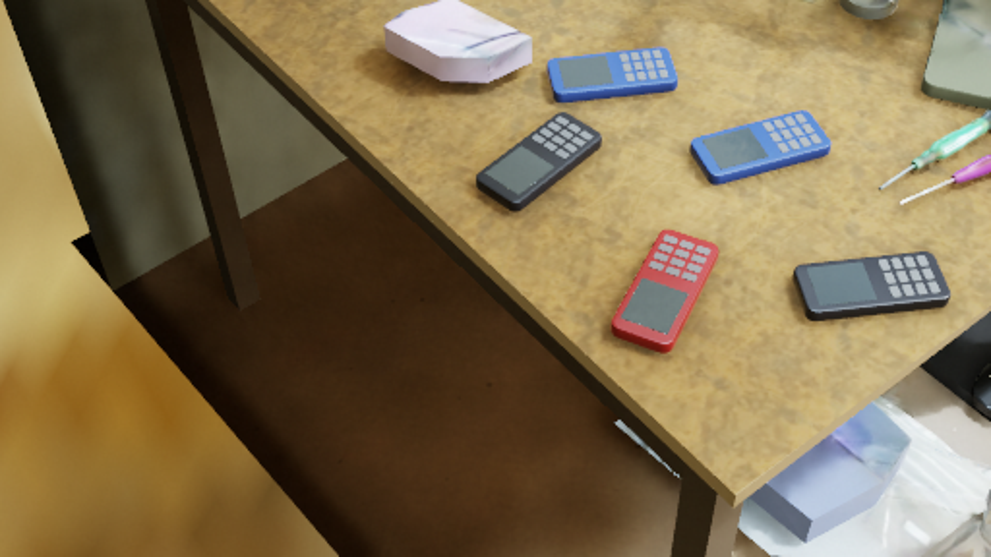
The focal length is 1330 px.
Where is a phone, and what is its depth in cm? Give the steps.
Location: (779, 151)
Edge pixels: (696, 164), (822, 130)
Size in pixels = sqrt((822 - 696)^2 + (164 - 130)^2) = 131 px
True size ≈ 11.2 cm
Depth = focal length * true size / size in pixels = 1330 * 11.2 / 131 = 113.7 cm
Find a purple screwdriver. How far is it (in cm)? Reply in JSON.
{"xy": [984, 163], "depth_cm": 108.5}
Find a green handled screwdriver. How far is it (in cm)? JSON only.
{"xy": [939, 153], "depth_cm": 109.9}
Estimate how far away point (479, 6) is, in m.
1.262
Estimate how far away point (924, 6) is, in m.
1.245
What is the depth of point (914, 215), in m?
1.071
